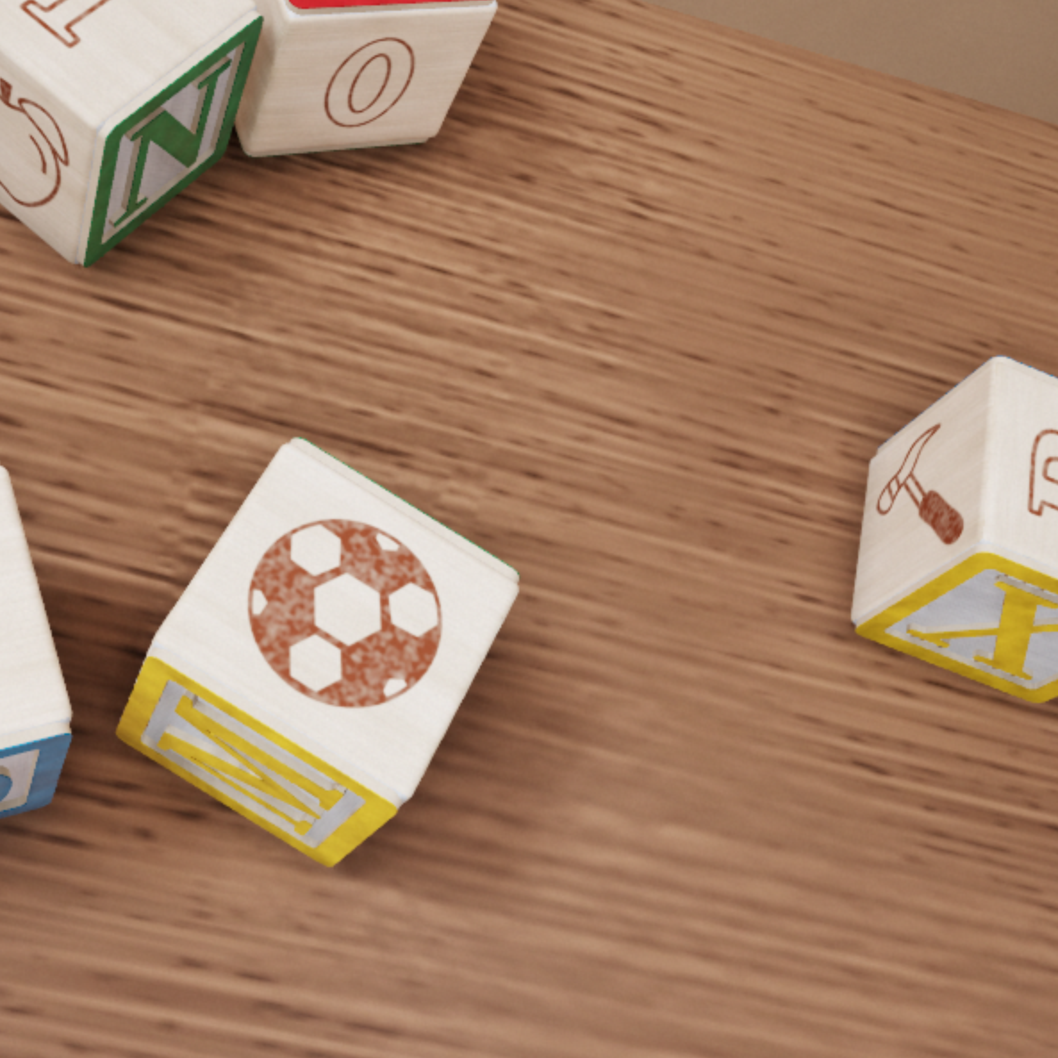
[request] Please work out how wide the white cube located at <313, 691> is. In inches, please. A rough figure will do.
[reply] 1 inch
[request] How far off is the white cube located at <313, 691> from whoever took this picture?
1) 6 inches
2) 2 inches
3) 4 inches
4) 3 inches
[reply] 1) 6 inches
